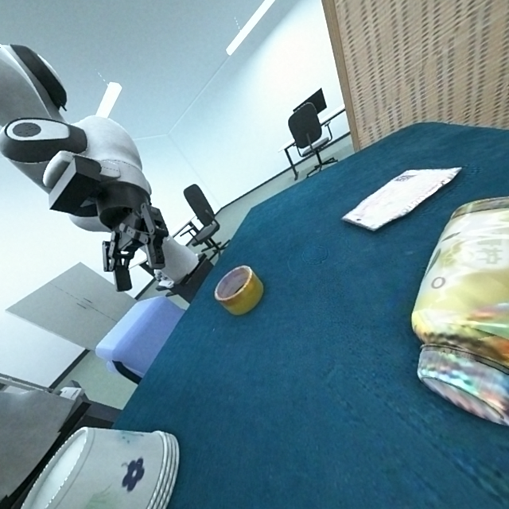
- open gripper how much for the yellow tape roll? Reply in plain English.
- The span of the yellow tape roll from edge to edge is 83 millimetres.
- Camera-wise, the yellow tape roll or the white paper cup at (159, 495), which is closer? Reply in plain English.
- Comparing the yellow tape roll and the white paper cup at (159, 495), the smaller distance from the camera belongs to the white paper cup.
